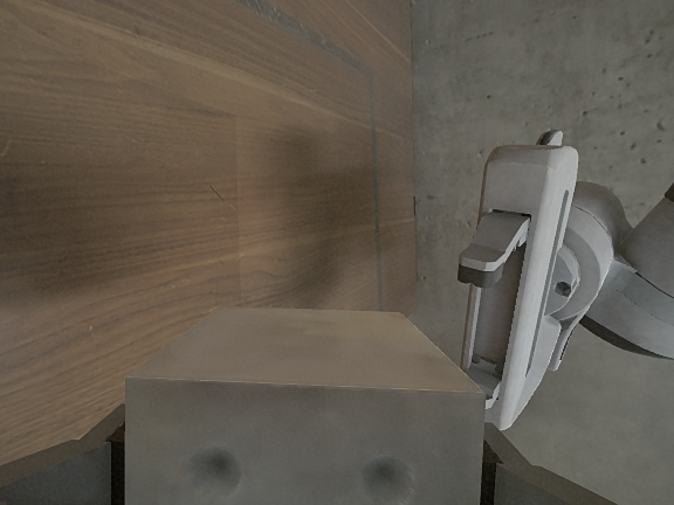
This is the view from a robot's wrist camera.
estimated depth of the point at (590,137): 69.9 cm
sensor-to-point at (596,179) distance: 70.3 cm
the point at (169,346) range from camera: 6.5 cm
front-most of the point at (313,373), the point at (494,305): the point at (313,373)
